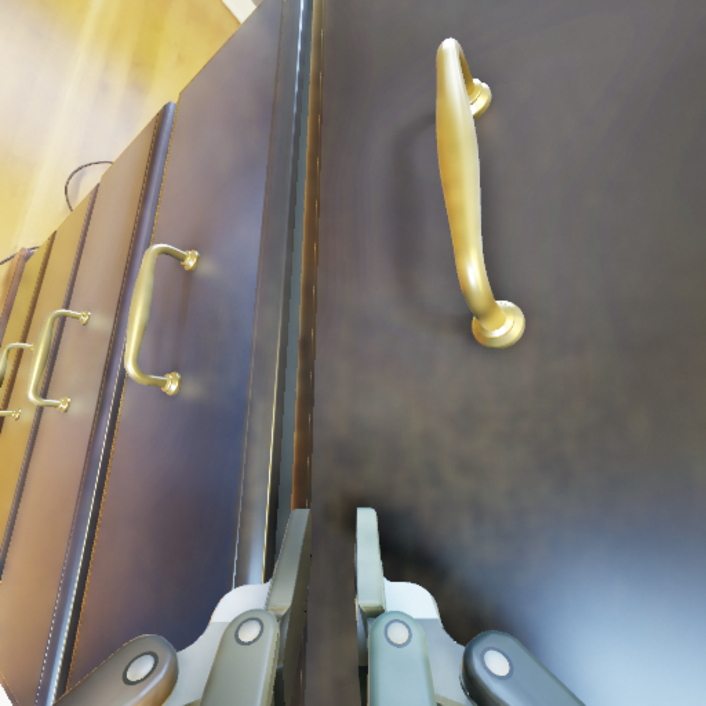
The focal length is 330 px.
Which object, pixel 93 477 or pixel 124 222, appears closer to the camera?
pixel 93 477

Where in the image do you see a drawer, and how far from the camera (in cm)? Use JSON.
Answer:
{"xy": [170, 495], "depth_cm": 20.5}

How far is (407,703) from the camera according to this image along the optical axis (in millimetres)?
57

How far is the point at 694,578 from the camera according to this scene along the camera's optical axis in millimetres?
75

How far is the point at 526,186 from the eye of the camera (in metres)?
0.116

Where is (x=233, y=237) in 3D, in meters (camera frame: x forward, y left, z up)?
(0.230, 0.082, 0.079)

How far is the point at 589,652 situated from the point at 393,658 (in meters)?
0.055

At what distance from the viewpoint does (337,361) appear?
0.486 ft

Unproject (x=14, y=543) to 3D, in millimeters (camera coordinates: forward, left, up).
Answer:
(346, 352, -198)

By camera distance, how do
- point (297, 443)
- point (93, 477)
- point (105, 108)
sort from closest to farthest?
point (297, 443) → point (93, 477) → point (105, 108)

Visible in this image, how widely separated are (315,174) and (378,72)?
0.196 ft

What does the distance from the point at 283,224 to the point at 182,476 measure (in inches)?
6.55

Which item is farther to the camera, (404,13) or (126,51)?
(126,51)

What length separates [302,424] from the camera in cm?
15.3

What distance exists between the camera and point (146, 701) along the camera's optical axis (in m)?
0.058

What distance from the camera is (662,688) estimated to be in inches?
2.91

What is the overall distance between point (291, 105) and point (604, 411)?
0.261 meters

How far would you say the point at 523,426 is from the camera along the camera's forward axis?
0.101 meters
